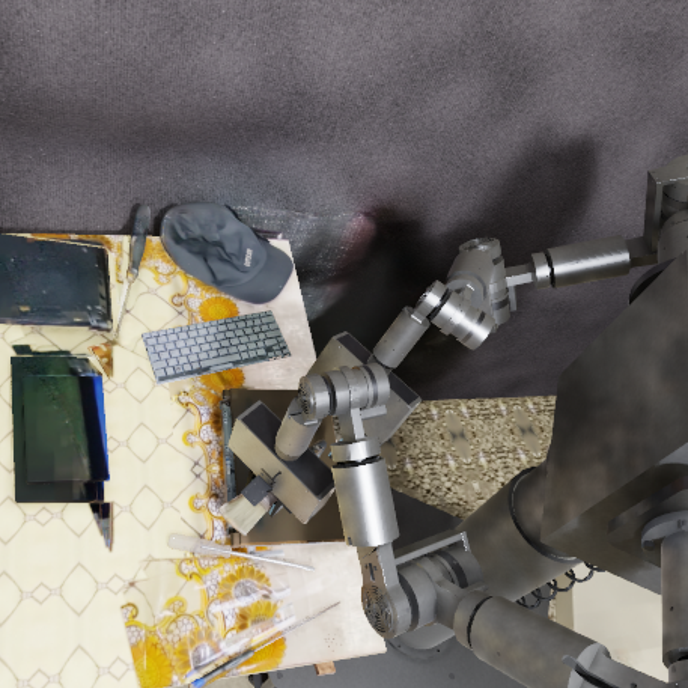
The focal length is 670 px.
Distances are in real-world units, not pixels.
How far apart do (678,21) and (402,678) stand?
142.8 centimetres

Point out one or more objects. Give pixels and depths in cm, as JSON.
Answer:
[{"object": "grey handled screwdriver", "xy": [136, 250], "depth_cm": 127.1}, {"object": "grey laptop keyboard", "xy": [185, 356], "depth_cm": 118.7}, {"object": "clear handled screwdriver", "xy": [207, 550], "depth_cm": 99.3}, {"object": "dark grey cap", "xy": [226, 244], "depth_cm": 134.1}]

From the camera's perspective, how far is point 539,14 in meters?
1.230

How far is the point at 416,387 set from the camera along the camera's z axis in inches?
91.60

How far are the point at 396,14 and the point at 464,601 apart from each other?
940 mm

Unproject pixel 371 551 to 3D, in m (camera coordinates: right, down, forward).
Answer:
(0.029, 0.233, 0.765)

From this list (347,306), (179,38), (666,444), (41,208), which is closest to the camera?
(666,444)

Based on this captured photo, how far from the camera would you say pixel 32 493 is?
0.965 metres

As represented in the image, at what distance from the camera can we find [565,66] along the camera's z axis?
1.333 meters

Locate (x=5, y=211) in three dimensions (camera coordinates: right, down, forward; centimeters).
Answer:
(-69.3, -27.1, 131.3)

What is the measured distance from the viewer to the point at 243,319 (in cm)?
127.1

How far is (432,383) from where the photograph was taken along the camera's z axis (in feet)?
7.621

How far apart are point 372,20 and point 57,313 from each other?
74.9 centimetres

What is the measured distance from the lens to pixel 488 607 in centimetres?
70.5

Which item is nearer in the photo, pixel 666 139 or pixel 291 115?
pixel 291 115

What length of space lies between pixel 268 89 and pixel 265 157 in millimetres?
189

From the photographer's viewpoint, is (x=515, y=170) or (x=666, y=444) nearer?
(x=666, y=444)

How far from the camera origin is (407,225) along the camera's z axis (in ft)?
5.071
